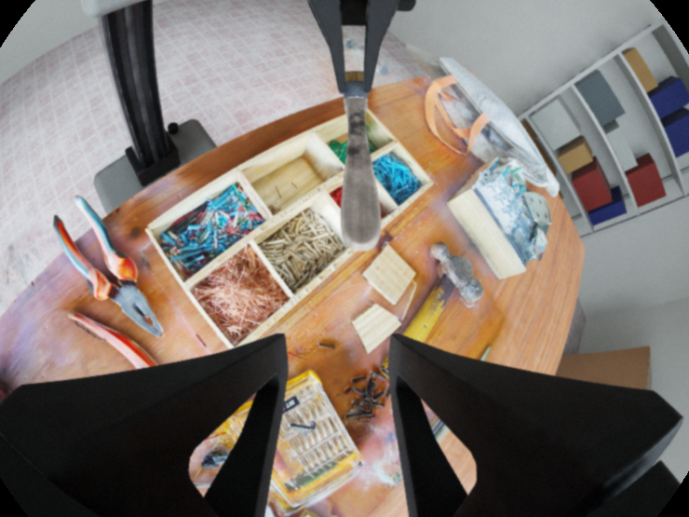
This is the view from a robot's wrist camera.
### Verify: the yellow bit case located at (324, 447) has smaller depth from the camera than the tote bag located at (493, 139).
yes

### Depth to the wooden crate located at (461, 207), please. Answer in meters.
approx. 0.406 m

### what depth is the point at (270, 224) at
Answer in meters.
approx. 0.240 m

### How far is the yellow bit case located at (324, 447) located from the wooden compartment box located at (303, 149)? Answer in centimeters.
approx. 32.7 cm

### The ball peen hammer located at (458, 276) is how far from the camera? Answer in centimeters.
approx. 35.4 cm

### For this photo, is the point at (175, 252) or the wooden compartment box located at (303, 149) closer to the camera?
the point at (175, 252)

